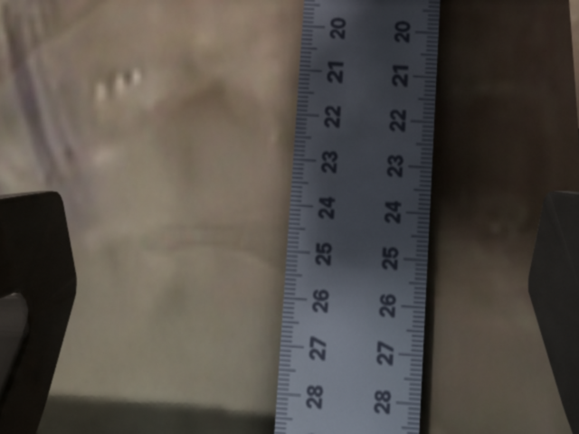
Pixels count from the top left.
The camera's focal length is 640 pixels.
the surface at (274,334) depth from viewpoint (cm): 14.2
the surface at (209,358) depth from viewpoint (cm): 14.3
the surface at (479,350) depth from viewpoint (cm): 14.0
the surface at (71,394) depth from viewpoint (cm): 14.3
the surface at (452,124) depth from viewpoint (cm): 14.4
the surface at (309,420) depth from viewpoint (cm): 13.3
